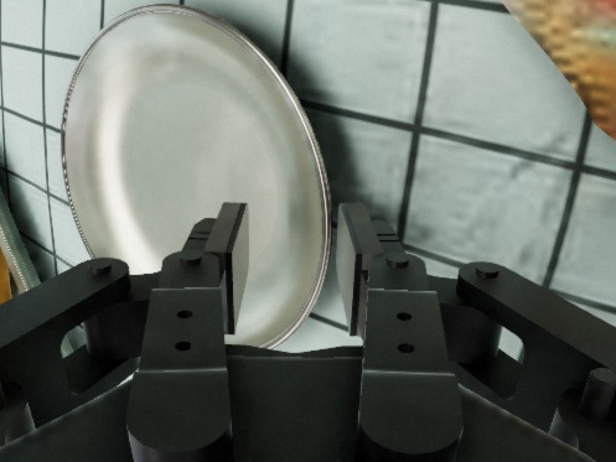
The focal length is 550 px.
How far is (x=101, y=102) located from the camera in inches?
8.06

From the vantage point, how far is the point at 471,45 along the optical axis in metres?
0.13

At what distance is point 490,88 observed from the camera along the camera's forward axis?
13.5 cm

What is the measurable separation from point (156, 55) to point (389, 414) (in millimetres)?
162

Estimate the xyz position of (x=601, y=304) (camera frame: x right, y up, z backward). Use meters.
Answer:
(0.081, -0.023, -0.138)

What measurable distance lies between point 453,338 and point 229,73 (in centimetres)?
11.1

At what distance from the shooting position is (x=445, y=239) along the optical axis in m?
0.16

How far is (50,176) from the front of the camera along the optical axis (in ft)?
0.83

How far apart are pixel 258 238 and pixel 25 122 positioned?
0.504 ft

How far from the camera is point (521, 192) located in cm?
14.0

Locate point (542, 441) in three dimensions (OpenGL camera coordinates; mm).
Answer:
(31, -29, -66)

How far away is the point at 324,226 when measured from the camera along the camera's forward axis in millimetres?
155

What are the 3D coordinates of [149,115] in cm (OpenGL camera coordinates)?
(-6.1, 4.3, -20.0)

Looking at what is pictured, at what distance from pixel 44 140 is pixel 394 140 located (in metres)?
0.18

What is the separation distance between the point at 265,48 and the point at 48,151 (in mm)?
143

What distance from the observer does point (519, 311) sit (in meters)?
0.10

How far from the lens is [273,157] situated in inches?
6.93
